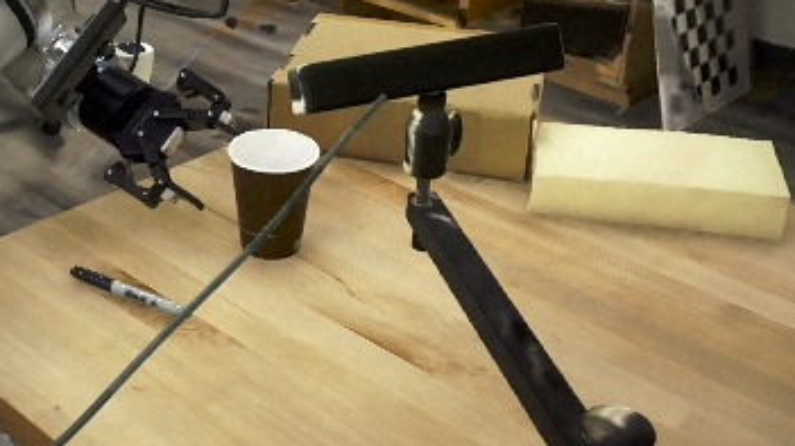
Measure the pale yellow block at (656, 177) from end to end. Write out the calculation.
Real size ~ 25.5 cm
Edge pixels: (534, 164), (790, 192)
Size in pixels = sqrt((790 - 534)**2 + (192 - 164)**2) = 258 px
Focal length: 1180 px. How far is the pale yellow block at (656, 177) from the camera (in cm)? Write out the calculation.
Distance from the camera = focal length * real size / size in pixels = 1180 * 25.5 / 258 = 116.6 cm
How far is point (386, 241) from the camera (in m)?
1.201
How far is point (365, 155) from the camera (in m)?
1.356
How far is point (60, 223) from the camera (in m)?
1.221
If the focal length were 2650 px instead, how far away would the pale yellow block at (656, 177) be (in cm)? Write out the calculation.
Distance from the camera = focal length * real size / size in pixels = 2650 * 25.5 / 258 = 261.9 cm
